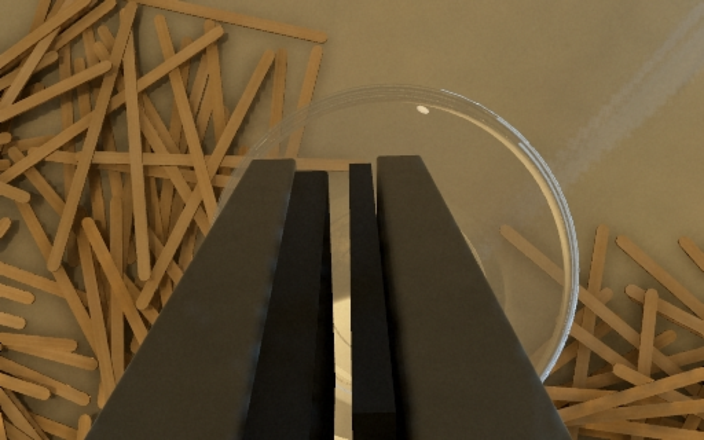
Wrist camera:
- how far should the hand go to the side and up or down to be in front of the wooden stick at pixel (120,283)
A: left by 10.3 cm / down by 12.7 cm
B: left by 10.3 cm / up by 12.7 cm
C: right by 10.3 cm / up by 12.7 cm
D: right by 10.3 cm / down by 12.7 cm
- A: left by 10.3 cm / down by 12.7 cm
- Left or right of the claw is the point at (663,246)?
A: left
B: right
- B: right
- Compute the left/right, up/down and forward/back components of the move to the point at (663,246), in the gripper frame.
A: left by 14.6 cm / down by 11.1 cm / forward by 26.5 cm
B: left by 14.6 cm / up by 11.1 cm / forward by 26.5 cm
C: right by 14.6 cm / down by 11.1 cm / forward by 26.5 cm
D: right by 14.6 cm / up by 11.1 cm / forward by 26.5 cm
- C: right by 14.6 cm / down by 11.1 cm / forward by 26.5 cm
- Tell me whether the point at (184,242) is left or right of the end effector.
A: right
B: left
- B: left
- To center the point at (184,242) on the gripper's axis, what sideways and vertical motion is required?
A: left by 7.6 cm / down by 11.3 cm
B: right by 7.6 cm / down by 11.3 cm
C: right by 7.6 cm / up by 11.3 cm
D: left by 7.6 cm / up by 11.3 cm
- A: left by 7.6 cm / down by 11.3 cm
